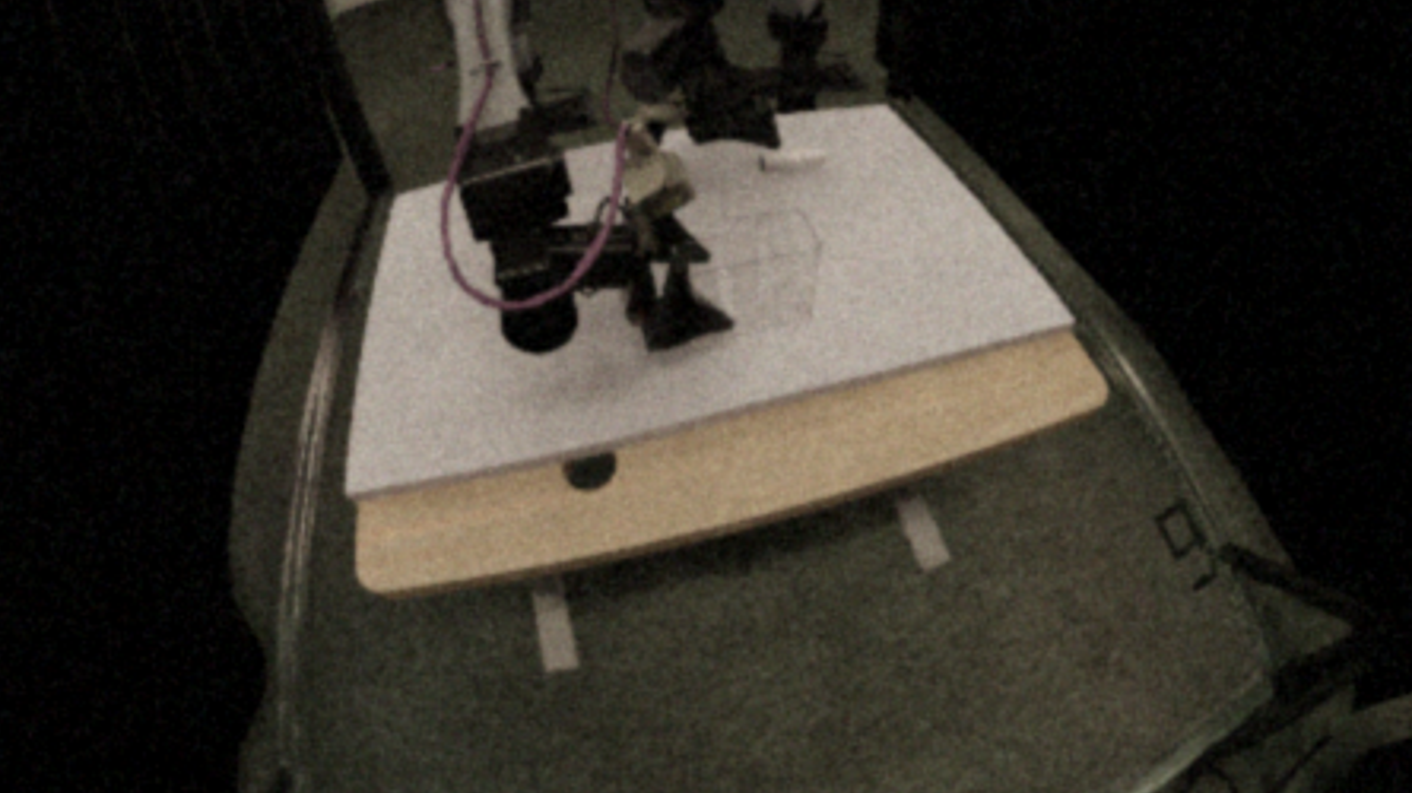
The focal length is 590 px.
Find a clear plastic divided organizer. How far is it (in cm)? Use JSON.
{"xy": [778, 274], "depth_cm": 53.0}
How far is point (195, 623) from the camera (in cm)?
66.8
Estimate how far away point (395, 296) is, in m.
0.629
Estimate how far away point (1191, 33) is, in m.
0.870
